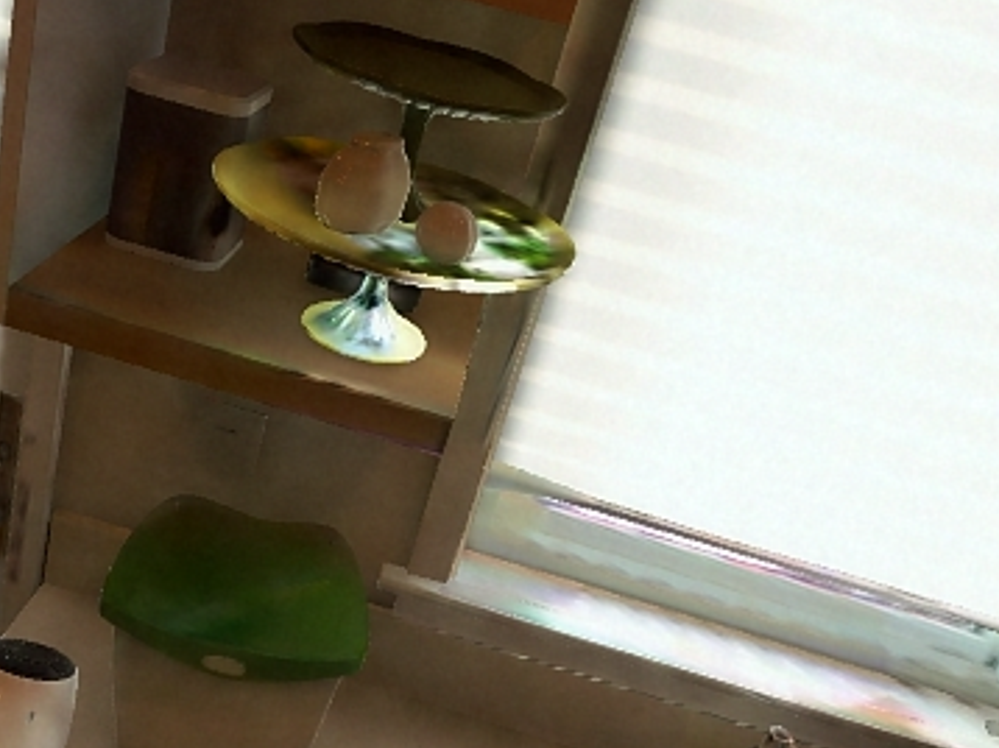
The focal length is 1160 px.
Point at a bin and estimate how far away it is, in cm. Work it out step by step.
Position in the image: (219, 587)
Edges: (106, 620), (345, 675)
Span in pixels = sqrt((345 - 106)^2 + (675 - 620)^2) = 245 px
Actual span: about 23.8 cm
Distance = focal length * actual span / span in pixels = 1160 * 23.8 / 245 = 112.7 cm
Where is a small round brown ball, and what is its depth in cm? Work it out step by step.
Position in the image: (459, 238)
Edges: (418, 219), (476, 248)
Span in pixels = sqrt((476 - 418)^2 + (248 - 219)^2) = 65 px
Actual span: about 5.1 cm
Distance = focal length * actual span / span in pixels = 1160 * 5.1 / 65 = 91.0 cm
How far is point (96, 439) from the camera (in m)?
1.38
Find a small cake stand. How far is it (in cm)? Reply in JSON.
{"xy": [509, 90], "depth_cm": 95.4}
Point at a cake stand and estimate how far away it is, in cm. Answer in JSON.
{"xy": [537, 252], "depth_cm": 98.5}
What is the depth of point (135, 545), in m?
1.19
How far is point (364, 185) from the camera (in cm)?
88.5
